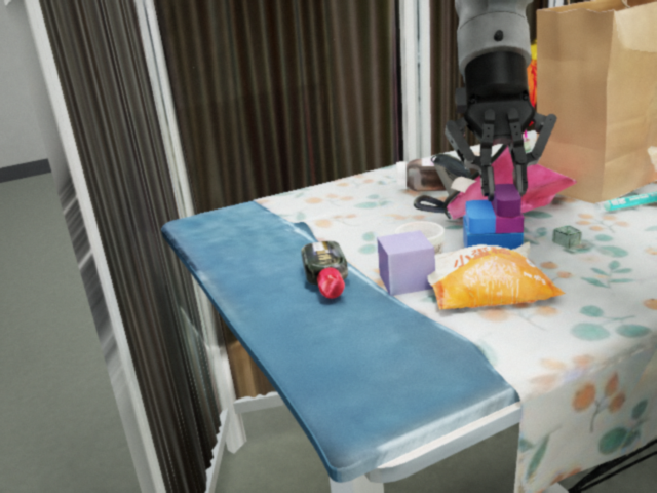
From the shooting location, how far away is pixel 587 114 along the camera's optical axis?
84.4 cm

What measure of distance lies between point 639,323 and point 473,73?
13.73 inches

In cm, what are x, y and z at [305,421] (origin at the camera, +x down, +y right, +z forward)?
(14.4, -1.9, 52.2)

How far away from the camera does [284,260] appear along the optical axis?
2.650 ft

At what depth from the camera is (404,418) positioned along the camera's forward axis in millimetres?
511

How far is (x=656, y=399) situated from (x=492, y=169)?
301mm

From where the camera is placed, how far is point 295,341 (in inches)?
24.84

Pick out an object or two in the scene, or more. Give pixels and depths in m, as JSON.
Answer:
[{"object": "purple toy brick", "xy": [504, 213], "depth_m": 0.718}, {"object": "small transparent greenish cube", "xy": [562, 234], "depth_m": 0.758}, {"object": "purple cube", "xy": [400, 273], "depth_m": 0.686}, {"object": "black bottle", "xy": [329, 253], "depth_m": 0.741}, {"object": "teal tube", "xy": [624, 204], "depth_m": 0.844}]

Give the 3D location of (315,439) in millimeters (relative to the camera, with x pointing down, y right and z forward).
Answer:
(153, -10, 502)

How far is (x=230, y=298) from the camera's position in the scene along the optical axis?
28.62 inches

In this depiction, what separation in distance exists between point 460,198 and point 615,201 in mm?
204

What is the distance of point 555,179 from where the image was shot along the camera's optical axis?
0.838m

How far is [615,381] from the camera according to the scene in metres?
0.576

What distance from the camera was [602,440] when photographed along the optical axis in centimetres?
61.2

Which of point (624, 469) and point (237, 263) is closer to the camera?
point (237, 263)

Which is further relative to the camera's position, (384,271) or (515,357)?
(384,271)

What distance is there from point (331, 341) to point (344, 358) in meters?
0.034

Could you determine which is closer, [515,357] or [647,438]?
[515,357]
